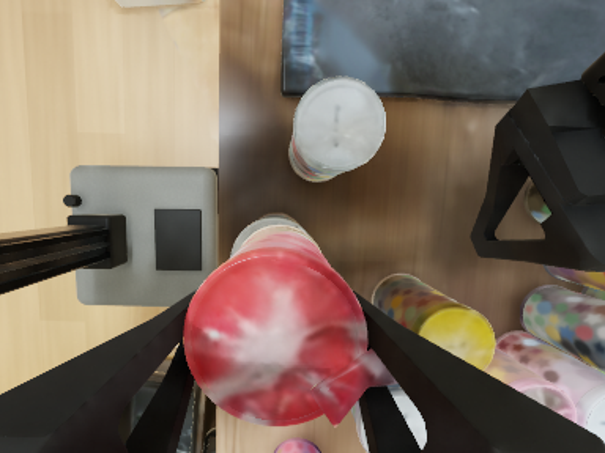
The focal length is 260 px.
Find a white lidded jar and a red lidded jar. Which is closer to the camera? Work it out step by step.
White lidded jar: pixel (555, 307), depth: about 25.7 cm
Red lidded jar: pixel (358, 378), depth: about 8.2 cm
Compare the depths: 8.2 < 25.7
Answer: red lidded jar
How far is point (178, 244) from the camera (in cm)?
82.7
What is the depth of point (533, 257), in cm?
10.8
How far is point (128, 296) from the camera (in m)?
0.853
